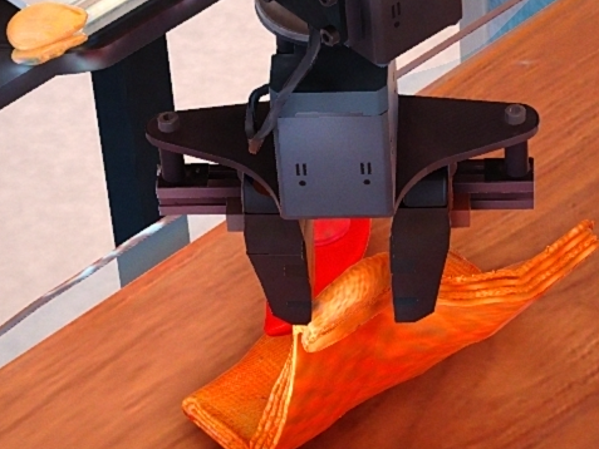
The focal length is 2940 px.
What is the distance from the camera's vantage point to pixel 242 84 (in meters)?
2.12

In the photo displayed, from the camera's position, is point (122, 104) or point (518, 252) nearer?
point (518, 252)

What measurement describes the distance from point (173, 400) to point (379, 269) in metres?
0.12

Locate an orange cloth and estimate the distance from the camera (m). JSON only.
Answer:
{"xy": [319, 375], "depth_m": 0.823}

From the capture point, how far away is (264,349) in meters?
0.88

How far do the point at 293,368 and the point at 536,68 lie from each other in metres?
0.22

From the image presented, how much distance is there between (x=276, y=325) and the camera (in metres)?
0.88

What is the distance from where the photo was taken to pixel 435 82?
988mm

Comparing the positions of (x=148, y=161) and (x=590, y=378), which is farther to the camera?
(x=148, y=161)

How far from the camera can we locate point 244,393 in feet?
2.86

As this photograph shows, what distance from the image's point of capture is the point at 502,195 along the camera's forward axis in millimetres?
767

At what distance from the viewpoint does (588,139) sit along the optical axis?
96.2cm

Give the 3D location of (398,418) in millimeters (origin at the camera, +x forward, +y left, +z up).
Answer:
(874, -29, -58)

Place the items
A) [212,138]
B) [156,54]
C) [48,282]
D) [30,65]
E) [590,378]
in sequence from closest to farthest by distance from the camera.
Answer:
[212,138], [590,378], [30,65], [156,54], [48,282]

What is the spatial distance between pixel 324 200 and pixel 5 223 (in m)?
1.32

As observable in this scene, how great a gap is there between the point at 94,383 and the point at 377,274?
0.447 ft

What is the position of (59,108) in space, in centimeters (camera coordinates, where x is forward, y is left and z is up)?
(211.6, 17.3, 8.4)

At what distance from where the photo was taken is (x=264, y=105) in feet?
2.50
